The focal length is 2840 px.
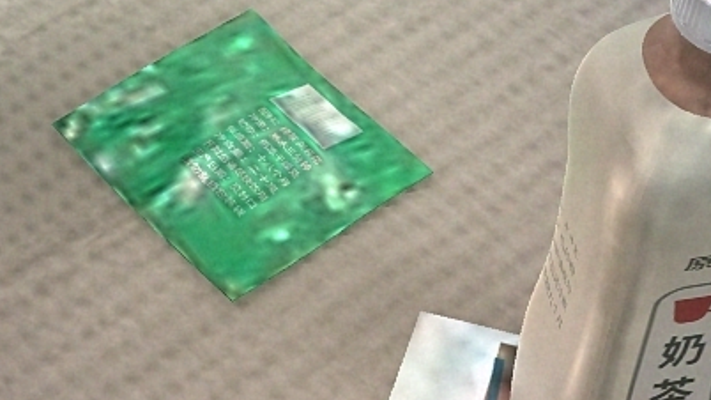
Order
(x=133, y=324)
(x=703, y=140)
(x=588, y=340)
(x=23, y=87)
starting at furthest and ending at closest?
(x=23, y=87)
(x=133, y=324)
(x=588, y=340)
(x=703, y=140)

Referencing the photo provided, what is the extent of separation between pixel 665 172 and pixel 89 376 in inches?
9.16

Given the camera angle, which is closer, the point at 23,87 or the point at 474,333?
the point at 474,333

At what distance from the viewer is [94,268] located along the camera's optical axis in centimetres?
91.4

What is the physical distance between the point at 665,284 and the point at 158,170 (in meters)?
0.232

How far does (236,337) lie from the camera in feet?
2.949

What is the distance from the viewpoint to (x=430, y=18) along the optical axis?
1.004 meters

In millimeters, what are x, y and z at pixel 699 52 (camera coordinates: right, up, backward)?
(87, 37, -719)

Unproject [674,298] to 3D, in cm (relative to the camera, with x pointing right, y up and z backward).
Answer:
(8.7, -2.7, -77.1)

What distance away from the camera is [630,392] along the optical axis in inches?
31.69

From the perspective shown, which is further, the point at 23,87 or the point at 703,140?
the point at 23,87

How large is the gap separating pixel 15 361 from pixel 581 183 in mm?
210

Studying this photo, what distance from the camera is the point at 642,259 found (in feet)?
2.469

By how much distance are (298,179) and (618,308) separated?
191mm

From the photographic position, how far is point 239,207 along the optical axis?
92.9 centimetres

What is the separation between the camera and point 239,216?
927 millimetres

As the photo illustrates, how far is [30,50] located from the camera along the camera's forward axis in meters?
0.978
